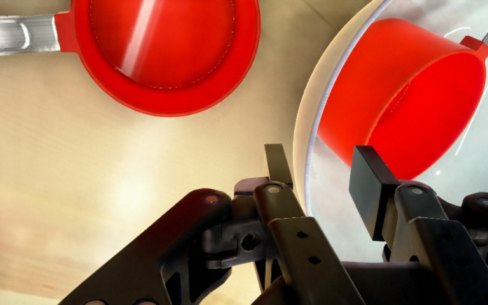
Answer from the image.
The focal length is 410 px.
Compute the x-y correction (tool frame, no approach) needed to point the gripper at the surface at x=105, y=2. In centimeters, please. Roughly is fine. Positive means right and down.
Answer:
-9, -6
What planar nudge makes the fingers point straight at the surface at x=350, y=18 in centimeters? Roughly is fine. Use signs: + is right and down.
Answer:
+4, -5
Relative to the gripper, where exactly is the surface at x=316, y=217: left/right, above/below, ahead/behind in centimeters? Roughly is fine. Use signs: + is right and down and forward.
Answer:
+1, +5, +4
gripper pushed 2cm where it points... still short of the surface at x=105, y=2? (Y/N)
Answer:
Y
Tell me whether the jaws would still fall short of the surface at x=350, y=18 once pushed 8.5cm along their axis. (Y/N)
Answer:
Y
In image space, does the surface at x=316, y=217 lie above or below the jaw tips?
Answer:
below
